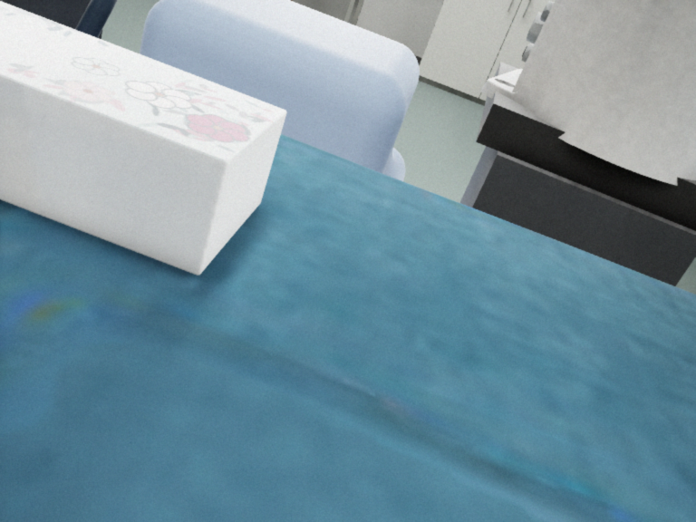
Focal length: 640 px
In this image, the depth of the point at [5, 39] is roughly 0.185 meters.
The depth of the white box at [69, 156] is 0.170 meters.
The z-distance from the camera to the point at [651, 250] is 0.411 meters.
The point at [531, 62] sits 0.429 meters from the camera.
